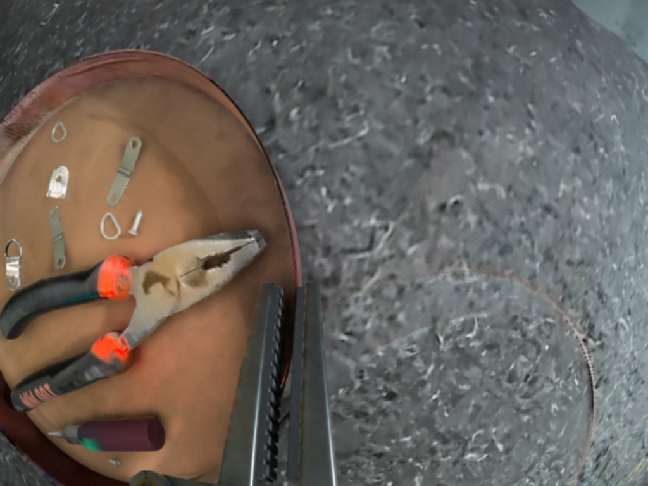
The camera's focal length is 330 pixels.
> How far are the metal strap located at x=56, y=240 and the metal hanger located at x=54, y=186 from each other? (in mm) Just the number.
30
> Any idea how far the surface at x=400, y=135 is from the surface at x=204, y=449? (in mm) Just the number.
186
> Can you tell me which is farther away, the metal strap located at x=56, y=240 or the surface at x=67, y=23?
surface at x=67, y=23
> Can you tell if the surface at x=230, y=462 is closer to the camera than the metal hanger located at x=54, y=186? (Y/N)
Y
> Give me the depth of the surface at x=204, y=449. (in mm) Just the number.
135
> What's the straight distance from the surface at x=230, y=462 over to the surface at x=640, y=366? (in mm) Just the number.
260
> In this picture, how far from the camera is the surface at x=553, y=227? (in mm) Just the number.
154
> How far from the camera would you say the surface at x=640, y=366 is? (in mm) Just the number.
146
